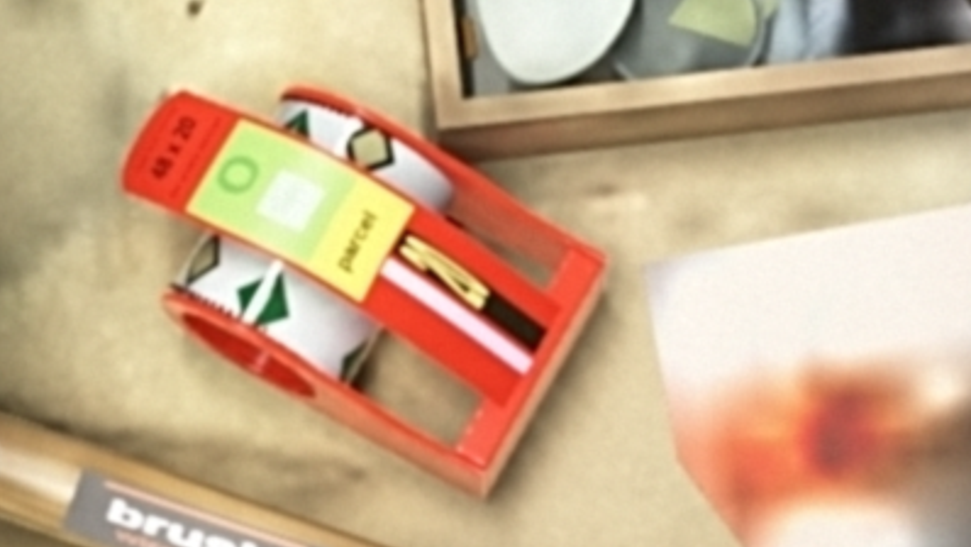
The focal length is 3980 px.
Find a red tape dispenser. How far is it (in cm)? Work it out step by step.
Location: (259, 282)
Edge pixels: (134, 141), (552, 380)
Span in the image = √((552 − 134)² + (380 − 141)²) = 482 px
Real span ≈ 10.2 cm
Depth = focal length × real span / span in the image = 3980 × 10.2 / 482 = 84.2 cm
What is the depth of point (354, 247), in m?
0.828
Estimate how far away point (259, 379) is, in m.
0.878
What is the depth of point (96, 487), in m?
0.854
